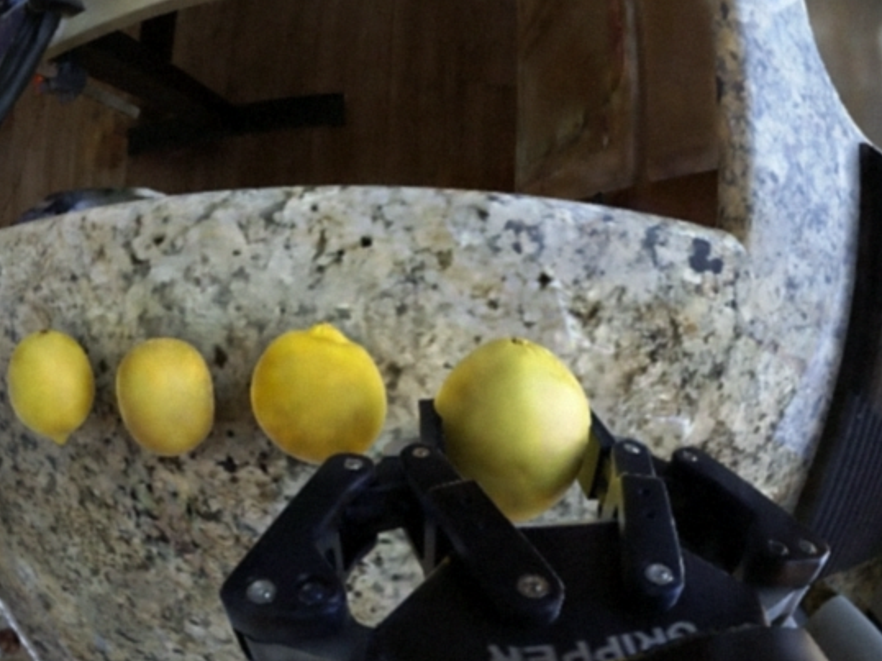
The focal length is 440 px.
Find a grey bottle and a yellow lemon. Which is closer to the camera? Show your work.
Grey bottle: at (871, 591), depth ~ 29.5 cm
Yellow lemon: at (295, 374), depth ~ 17.8 cm
Comparison: 17.8 < 29.5
Closer: yellow lemon
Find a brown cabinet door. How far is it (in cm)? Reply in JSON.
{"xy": [582, 154], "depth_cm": 53.5}
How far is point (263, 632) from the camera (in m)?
0.07
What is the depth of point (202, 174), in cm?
100.7
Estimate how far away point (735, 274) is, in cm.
21.7
